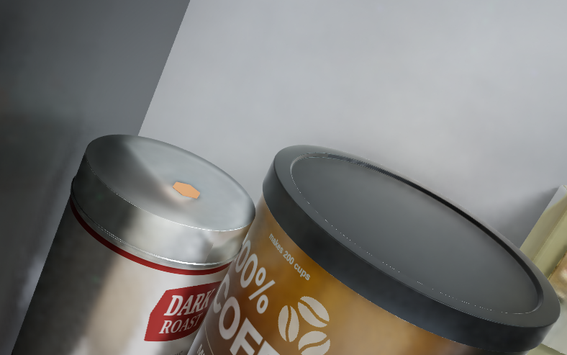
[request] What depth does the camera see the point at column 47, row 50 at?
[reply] 23.8 centimetres.
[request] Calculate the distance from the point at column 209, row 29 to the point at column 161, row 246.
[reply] 20.7 centimetres.
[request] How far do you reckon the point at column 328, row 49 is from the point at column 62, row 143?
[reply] 20.9 centimetres.
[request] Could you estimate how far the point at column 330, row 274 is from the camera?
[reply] 29.5 centimetres.
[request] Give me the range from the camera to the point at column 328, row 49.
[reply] 45.1 centimetres.
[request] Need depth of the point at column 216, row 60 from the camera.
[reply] 46.2 centimetres.
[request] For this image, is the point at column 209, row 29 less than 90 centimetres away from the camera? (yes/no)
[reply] Yes.
